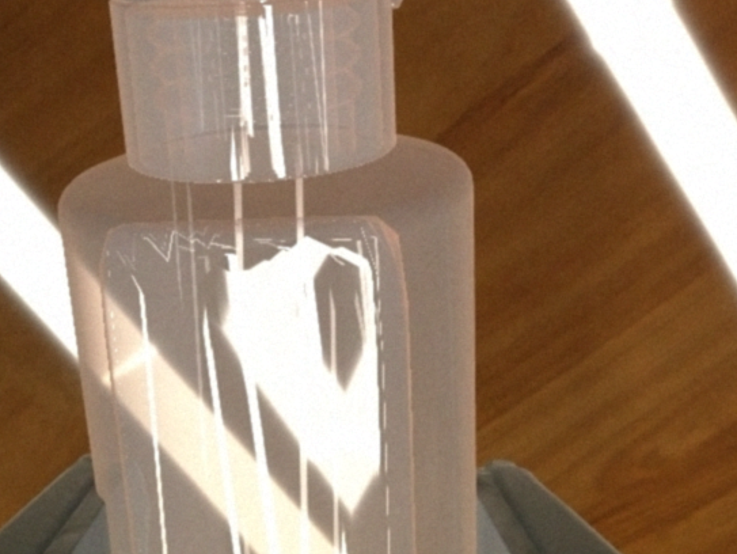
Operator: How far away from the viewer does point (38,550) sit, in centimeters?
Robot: It's about 10.8 cm away.
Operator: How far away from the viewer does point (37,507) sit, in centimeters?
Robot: It's about 12.0 cm away.
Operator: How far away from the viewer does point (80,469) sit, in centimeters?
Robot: It's about 13.4 cm away.
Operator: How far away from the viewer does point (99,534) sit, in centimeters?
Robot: It's about 12.0 cm away.
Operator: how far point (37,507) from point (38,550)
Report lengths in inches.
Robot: Close to 0.5 in.
